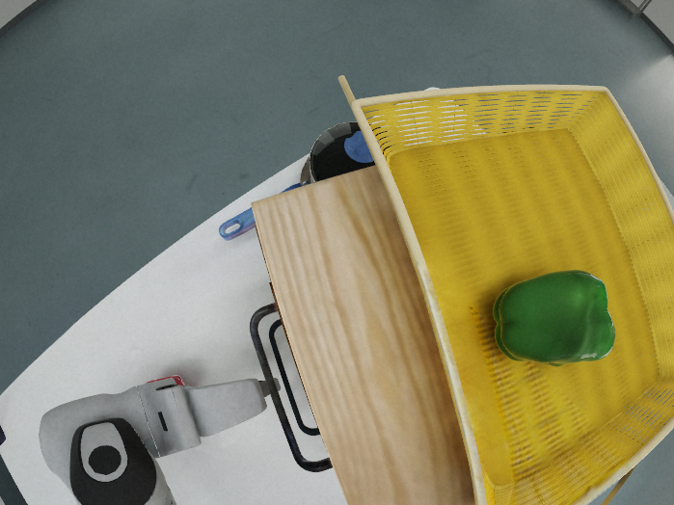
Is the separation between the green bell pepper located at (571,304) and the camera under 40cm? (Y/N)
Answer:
Y
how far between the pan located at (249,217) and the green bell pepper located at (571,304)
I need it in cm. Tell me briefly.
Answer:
Looks like 45cm.
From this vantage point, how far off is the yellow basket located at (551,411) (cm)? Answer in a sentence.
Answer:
It's 25cm away.
